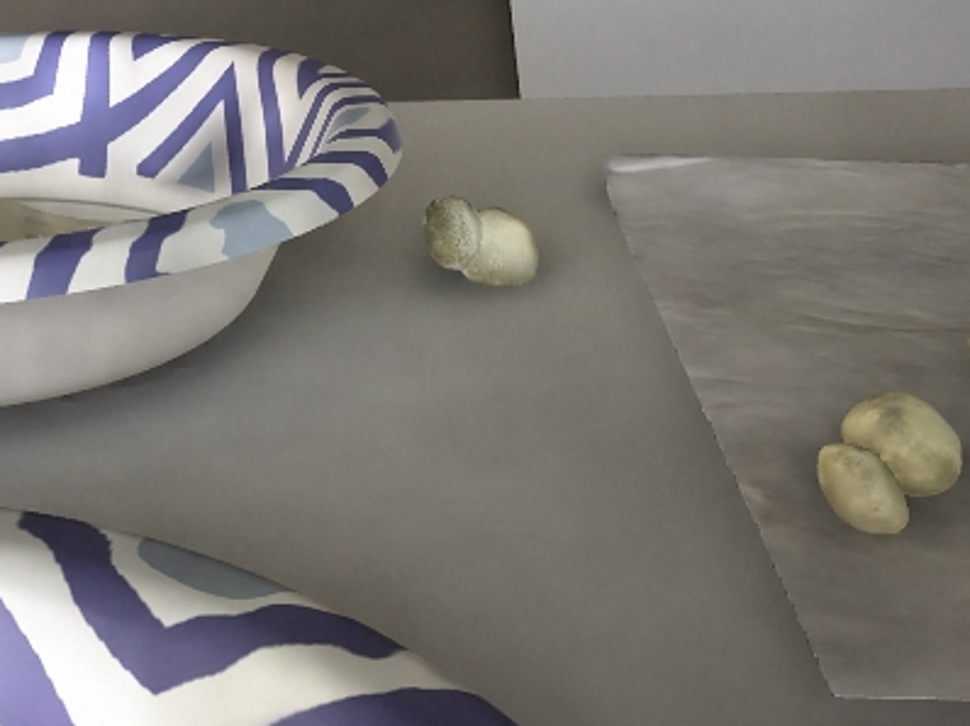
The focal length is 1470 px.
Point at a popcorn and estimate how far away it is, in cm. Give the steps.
Pixel: (924, 454)
Edges: (836, 512), (937, 411)
Size in the image = √((937 - 836)² + (512 - 411)²) = 143 px
True size ≈ 1.9 cm
Depth = focal length × true size / size in the image = 1470 × 1.9 / 143 = 19.5 cm
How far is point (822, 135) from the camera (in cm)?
35.9
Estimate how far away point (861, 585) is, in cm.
17.5
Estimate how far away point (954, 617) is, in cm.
16.9
